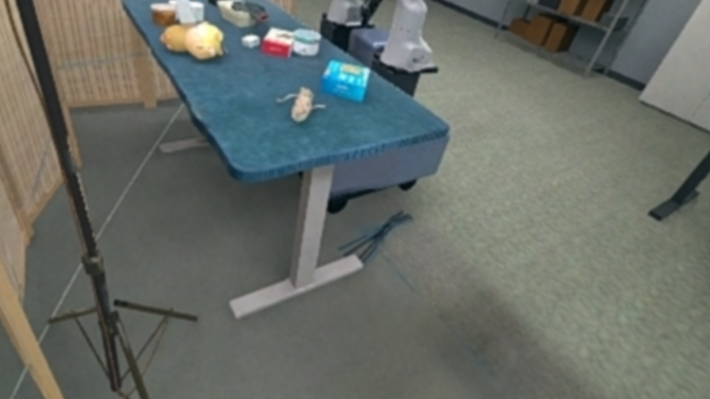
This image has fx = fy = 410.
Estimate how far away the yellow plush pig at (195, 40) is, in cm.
139.8
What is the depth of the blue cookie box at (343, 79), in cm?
130.6
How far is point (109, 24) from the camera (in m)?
2.112
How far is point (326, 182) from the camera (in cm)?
127.9
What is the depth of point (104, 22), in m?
2.096
